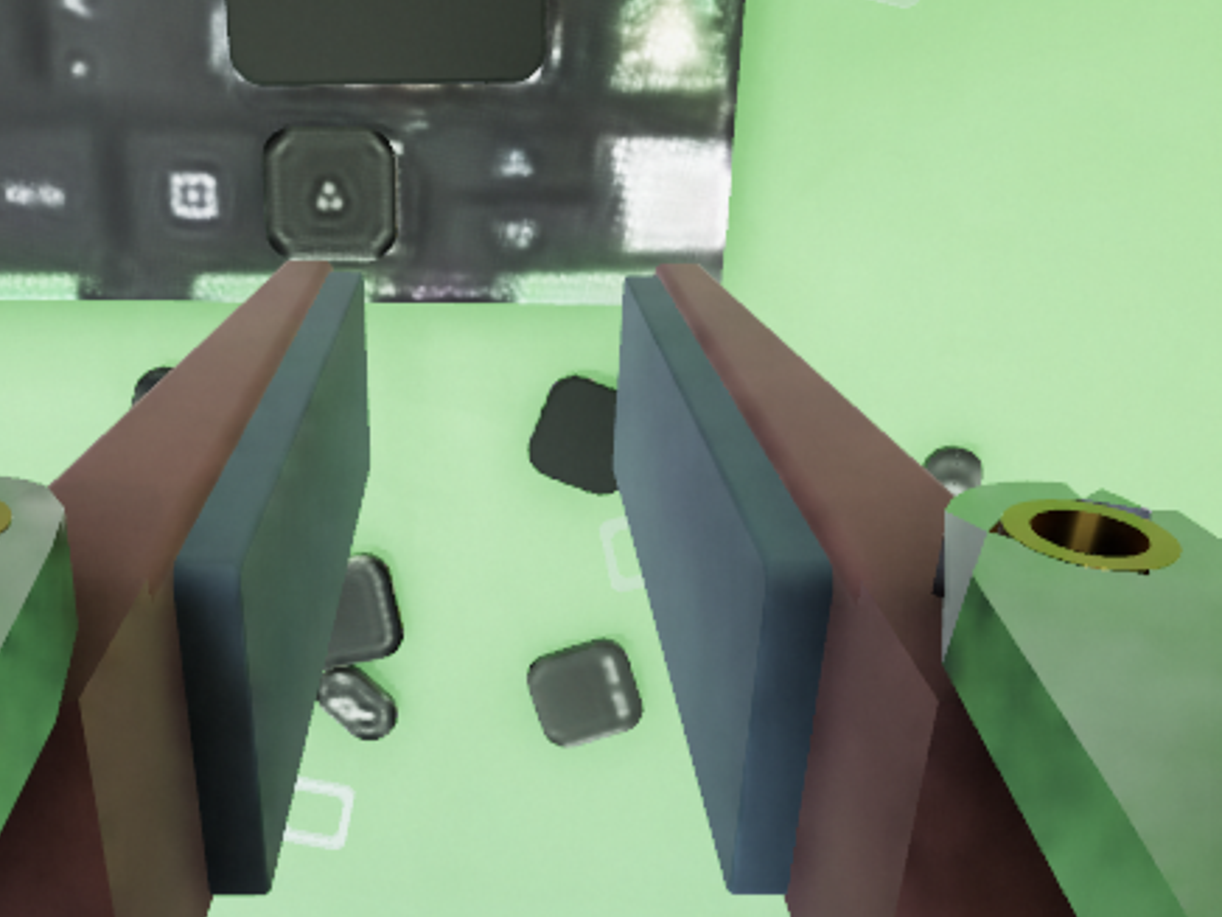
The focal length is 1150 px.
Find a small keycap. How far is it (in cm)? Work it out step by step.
Pixel: (573, 696)
Edge pixels: (535, 707), (632, 678)
Span in pixels = √((632 − 535)² + (707 − 678)²) = 101 px
Real span ≈ 1.5 cm
Depth = focal length × real span ÷ span in pixels = 1150 × 1.5 ÷ 101 = 17.1 cm
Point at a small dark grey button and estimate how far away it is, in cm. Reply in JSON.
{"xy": [348, 710], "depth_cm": 17.4}
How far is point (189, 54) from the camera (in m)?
0.145
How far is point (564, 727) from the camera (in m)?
0.175
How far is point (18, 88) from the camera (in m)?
0.146
